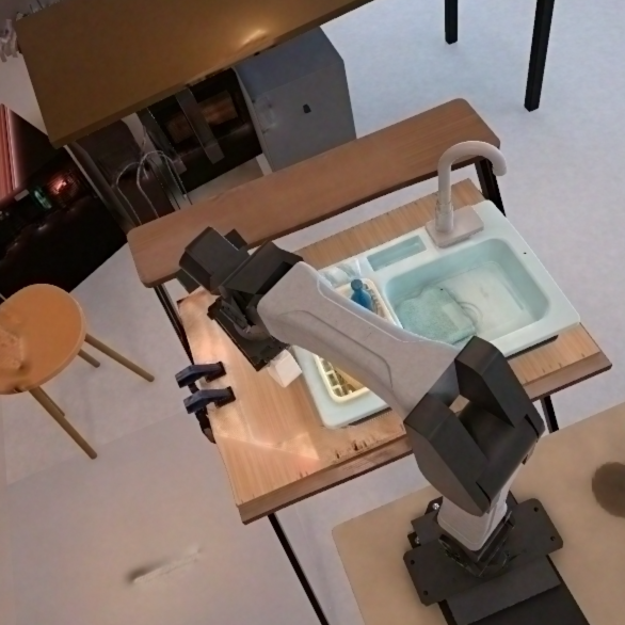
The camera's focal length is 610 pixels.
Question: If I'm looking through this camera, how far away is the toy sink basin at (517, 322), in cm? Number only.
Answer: 94.2

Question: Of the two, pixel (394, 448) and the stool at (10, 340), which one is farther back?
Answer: stool at (10, 340)

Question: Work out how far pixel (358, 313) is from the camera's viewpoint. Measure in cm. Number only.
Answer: 51.7

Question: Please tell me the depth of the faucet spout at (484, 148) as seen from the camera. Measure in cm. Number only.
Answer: 82.4

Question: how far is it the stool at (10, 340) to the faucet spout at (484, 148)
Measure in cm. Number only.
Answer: 126.2

